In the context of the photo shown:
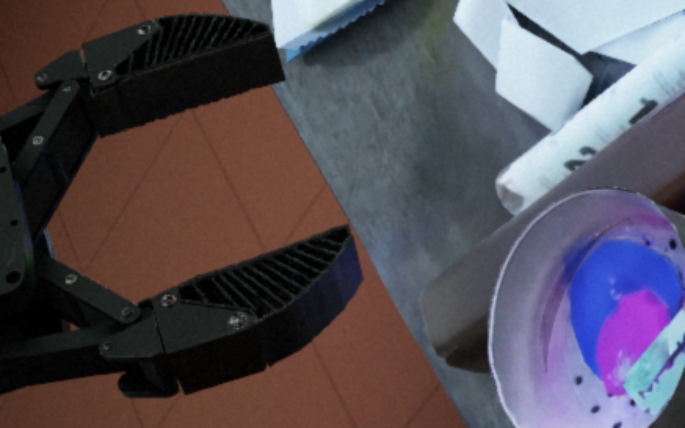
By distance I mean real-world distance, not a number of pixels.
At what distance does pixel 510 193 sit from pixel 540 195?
0.015m

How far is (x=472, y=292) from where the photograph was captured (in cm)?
71.1

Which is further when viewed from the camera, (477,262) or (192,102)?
(477,262)

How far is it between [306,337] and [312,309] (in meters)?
0.012

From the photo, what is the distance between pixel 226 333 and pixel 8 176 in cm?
9.9

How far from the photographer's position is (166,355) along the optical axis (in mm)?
479

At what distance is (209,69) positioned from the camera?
56.1 cm

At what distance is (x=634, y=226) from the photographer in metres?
0.608

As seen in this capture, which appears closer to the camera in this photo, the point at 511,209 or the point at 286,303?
the point at 286,303

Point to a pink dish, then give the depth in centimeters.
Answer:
(518, 306), 62.7 centimeters

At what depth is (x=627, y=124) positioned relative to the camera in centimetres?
67.4

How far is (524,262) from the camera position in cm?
62.3

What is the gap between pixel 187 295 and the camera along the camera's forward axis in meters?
0.496

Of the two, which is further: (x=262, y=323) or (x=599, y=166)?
(x=599, y=166)

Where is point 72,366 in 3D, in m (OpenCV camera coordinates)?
(-0.089, 0.050, 0.498)

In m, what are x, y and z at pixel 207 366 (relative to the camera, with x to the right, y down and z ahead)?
(-0.044, 0.049, 0.489)

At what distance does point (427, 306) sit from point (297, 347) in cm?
24.2

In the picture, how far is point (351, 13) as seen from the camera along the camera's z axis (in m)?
0.868
